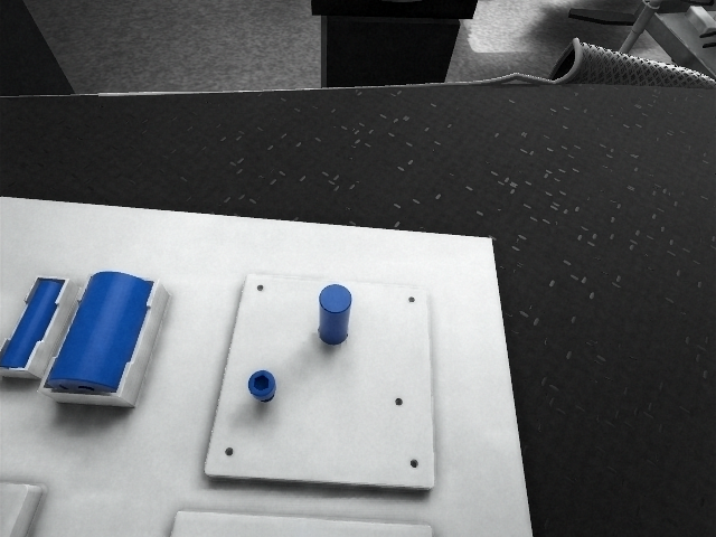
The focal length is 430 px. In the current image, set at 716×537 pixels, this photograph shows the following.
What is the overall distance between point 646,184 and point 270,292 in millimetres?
308

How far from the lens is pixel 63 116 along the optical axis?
0.334 meters

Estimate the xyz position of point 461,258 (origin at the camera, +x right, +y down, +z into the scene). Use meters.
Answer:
(0.069, -0.006, 0.286)

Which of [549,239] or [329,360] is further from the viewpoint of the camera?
[549,239]

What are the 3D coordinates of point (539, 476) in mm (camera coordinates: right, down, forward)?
(95, 108, 224)

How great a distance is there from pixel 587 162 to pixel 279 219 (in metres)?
0.254

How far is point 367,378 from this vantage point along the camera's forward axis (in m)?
0.231

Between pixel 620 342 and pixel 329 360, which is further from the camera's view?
pixel 620 342

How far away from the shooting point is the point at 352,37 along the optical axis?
452 mm

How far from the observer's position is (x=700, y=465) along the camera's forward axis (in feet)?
0.762

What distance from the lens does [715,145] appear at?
37.4 cm

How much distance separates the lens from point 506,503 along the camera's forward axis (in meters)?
0.212

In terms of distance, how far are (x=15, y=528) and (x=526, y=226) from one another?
32.8cm

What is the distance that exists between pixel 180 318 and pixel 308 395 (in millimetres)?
89

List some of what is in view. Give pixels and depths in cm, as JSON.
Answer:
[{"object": "small blue cylinder", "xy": [257, 387], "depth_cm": 21.0}, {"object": "thick blue cylinder", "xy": [121, 297], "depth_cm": 22.0}, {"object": "blue peg", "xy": [336, 316], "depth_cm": 20.8}, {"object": "thin blue rod", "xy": [22, 348], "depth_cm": 22.0}]

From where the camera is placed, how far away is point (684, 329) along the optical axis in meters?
0.276

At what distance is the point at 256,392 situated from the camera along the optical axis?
204mm

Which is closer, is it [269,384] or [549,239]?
[269,384]
